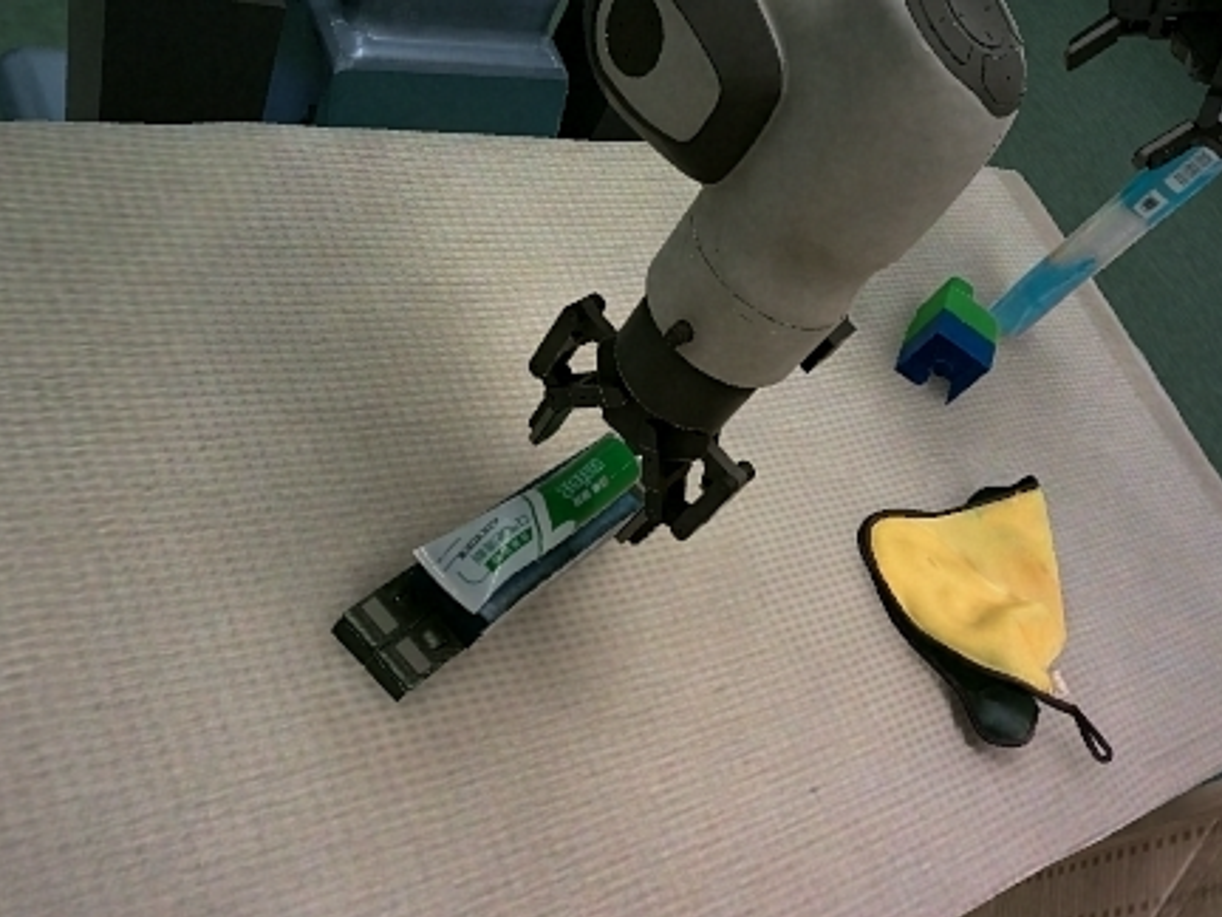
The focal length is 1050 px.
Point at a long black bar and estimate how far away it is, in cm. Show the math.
Location: (408, 641)
Endpoints: (370, 594), (429, 673)
Span in the image = sqrt((429 - 370)^2 + (673 - 594)^2) = 99 px
Real span ≈ 6.2 cm
Distance = focal length * real span / span in the image = 1050 * 6.2 / 99 = 65.8 cm
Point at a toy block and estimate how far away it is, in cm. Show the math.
Location: (940, 343)
Endpoints: (919, 384), (975, 328)
Span in the image = sqrt((975 - 919)^2 + (384 - 328)^2) = 79 px
Real span ≈ 7.3 cm
Distance = focal length * real span / span in the image = 1050 * 7.3 / 79 = 97.0 cm
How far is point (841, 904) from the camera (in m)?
0.722
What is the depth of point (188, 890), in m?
0.552
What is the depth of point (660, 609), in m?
0.768
